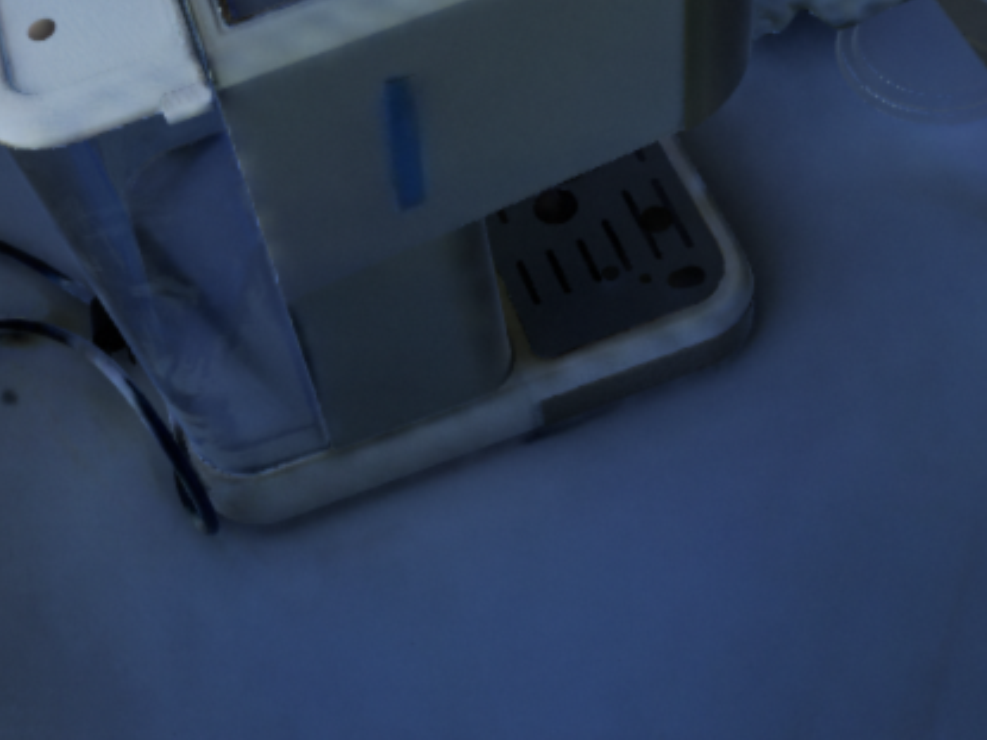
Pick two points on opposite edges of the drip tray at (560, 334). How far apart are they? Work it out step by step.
Physical size ~ 9.0 cm
Edge pixels: (509, 295), (699, 212)
Size in pixels = sqrt((699 - 509)**2 + (295 - 212)**2) = 207 px
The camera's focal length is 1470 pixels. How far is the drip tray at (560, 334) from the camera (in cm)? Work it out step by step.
Distance from the camera = focal length * physical size / size in pixels = 1470 * 9.0 / 207 = 63.9 cm
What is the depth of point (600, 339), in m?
0.613
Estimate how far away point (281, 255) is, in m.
0.488
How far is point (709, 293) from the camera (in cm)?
61.3
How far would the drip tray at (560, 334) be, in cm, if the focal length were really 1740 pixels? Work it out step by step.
Distance from the camera = focal length * physical size / size in pixels = 1740 * 9.0 / 207 = 75.7 cm
